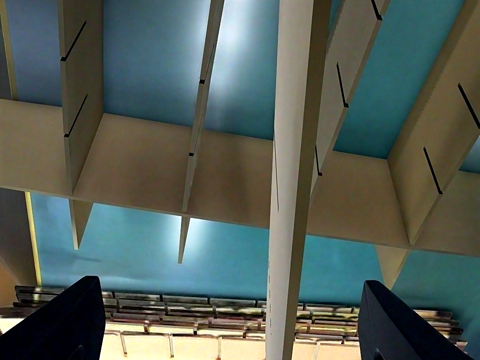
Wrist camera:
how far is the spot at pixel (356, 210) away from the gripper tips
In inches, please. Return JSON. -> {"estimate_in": 12.3}
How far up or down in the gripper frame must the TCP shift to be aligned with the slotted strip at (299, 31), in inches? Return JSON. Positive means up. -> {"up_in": 2.1}
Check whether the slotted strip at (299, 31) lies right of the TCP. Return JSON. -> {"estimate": true}
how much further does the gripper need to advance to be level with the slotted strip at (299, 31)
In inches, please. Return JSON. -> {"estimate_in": 1.0}
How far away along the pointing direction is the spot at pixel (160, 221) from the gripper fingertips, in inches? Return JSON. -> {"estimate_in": 13.8}
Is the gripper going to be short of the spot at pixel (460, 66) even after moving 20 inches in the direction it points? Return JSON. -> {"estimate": false}
